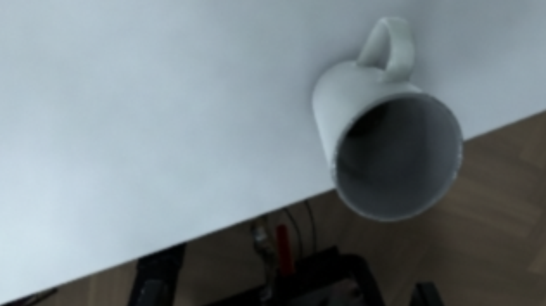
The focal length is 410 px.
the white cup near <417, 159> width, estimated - 7.3 cm
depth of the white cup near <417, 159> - 28.0 cm
